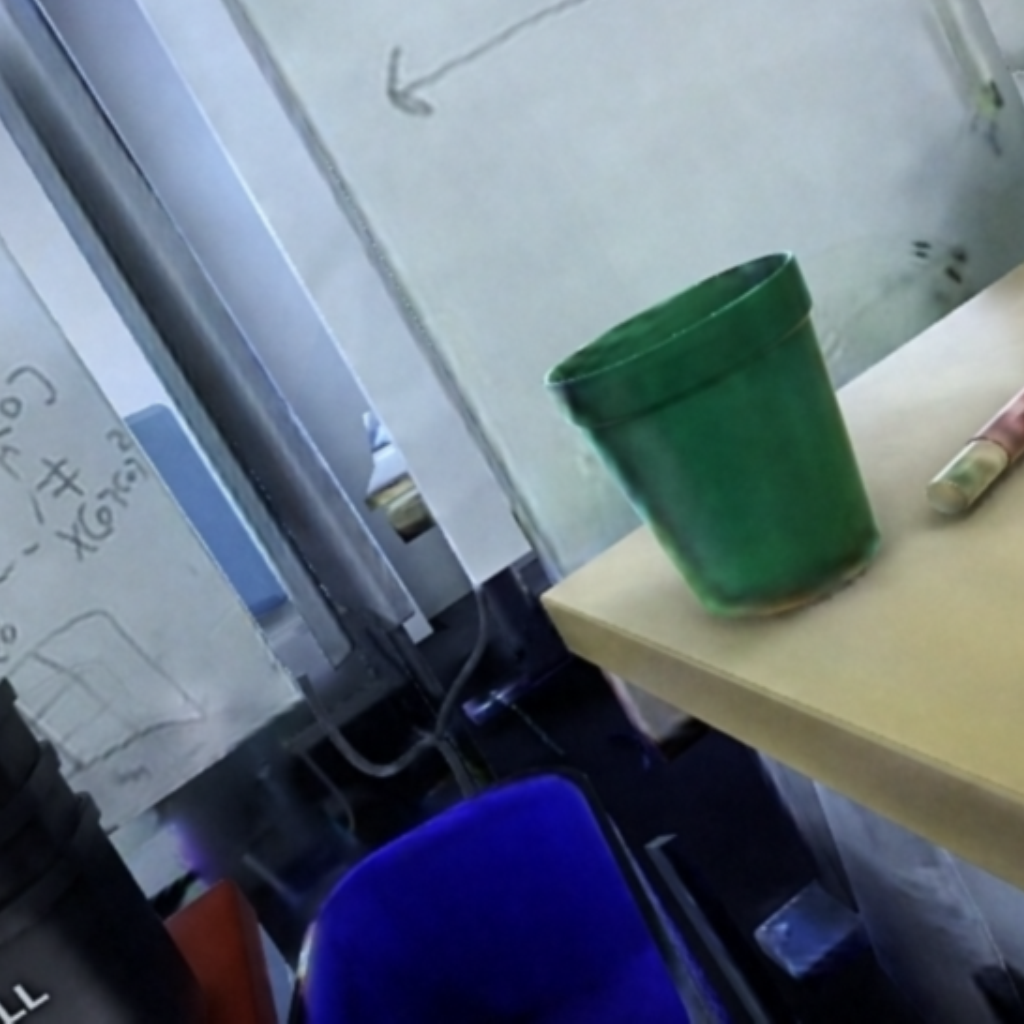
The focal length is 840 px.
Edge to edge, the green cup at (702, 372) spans 62 mm.
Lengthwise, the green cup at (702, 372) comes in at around 107 mm.
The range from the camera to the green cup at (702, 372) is 210 mm.
